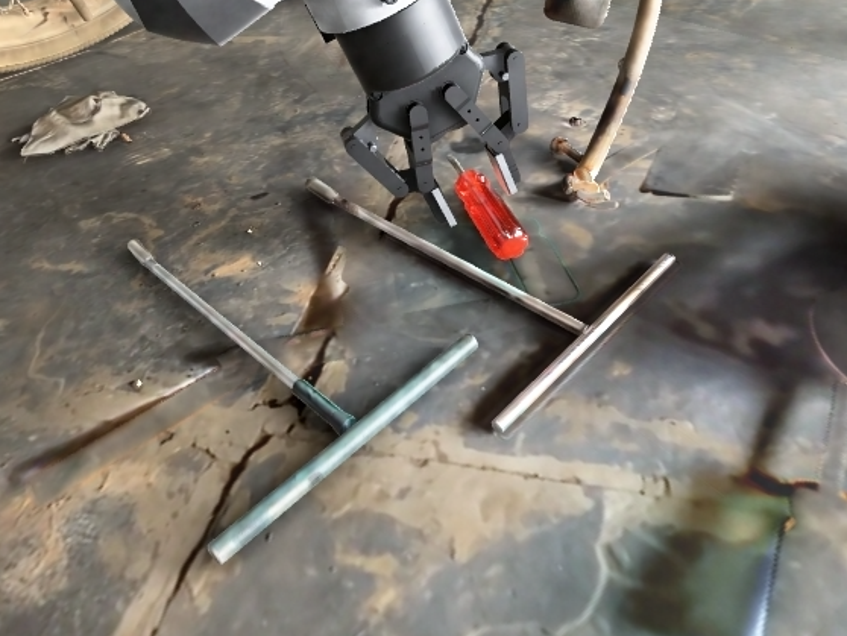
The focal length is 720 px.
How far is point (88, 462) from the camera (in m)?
0.422
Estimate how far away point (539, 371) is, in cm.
43.7
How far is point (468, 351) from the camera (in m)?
0.445
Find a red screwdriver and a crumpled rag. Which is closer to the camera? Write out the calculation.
Red screwdriver: at (497, 226), depth ~ 51.6 cm
Crumpled rag: at (94, 117), depth ~ 77.5 cm
Depths: 51.6 < 77.5
Closer: red screwdriver
